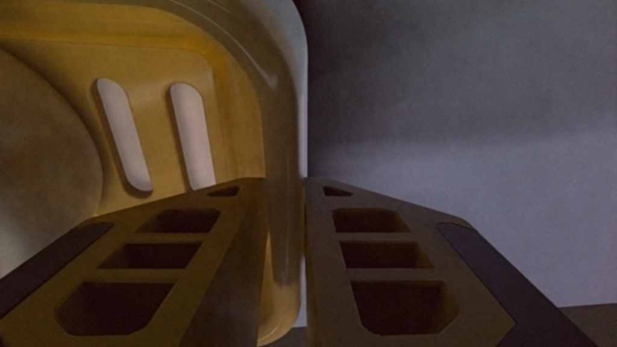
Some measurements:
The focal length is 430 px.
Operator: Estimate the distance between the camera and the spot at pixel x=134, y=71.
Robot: around 93 mm
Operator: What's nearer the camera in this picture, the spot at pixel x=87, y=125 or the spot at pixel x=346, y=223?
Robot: the spot at pixel x=346, y=223
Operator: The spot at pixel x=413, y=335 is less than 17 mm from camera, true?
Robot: no
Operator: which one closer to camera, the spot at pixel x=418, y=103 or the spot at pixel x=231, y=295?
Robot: the spot at pixel x=231, y=295
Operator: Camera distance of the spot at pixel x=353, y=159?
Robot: around 115 mm
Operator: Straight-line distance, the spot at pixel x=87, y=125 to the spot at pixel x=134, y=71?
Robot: around 22 mm
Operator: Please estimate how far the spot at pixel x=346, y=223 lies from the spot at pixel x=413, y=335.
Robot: around 35 mm
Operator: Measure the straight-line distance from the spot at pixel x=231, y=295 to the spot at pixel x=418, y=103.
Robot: around 66 mm
